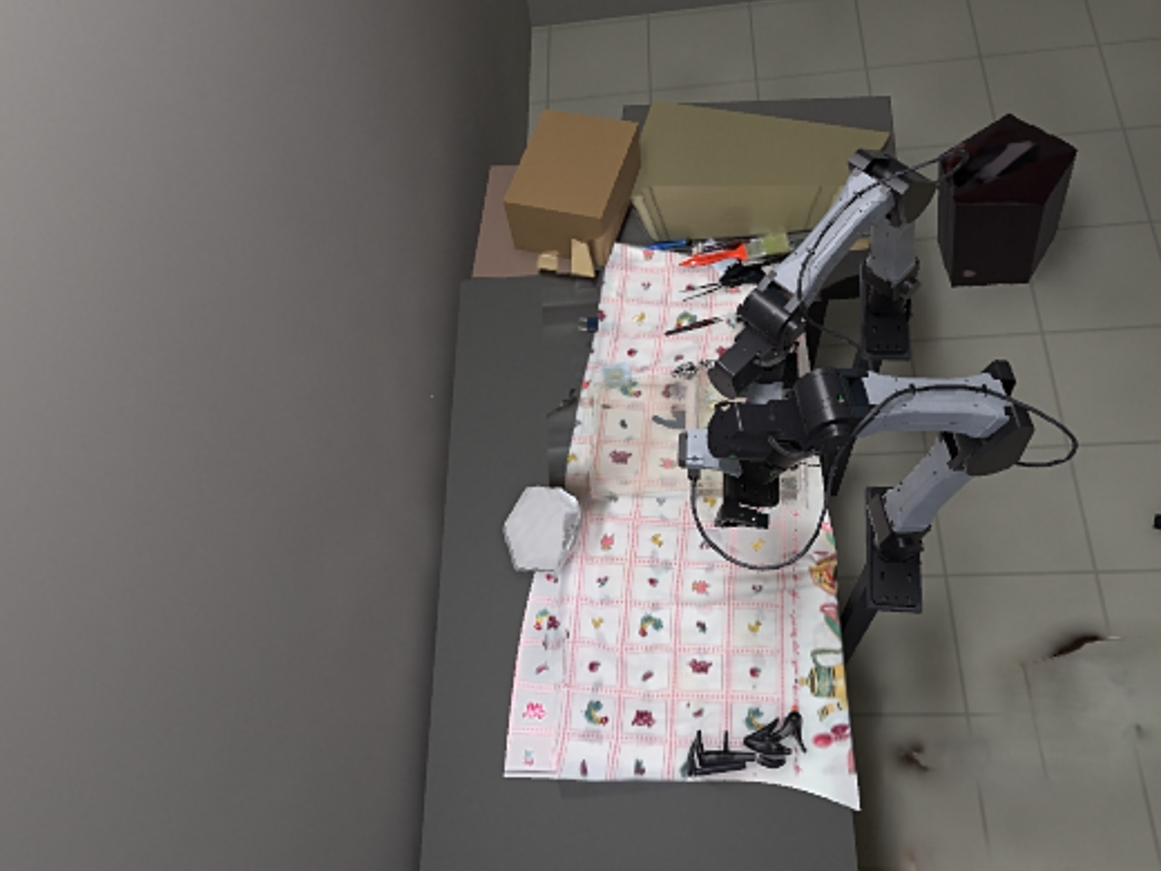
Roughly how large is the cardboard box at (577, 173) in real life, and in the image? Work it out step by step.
True size ≈ 27.1 cm
Edge pixels: (546, 254), (600, 116)
Size in pixels = sqrt((600 - 546)^2 + (254 - 116)^2) = 148 px
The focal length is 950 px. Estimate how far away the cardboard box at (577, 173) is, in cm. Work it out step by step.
Distance = focal length * true size / size in pixels = 950 * 27.1 / 148 = 174.0 cm
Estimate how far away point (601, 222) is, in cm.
171.1
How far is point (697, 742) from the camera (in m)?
1.424
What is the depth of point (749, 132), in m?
1.859
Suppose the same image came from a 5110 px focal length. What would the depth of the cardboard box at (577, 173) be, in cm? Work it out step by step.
Distance = focal length * true size / size in pixels = 5110 * 27.1 / 148 = 935.7 cm
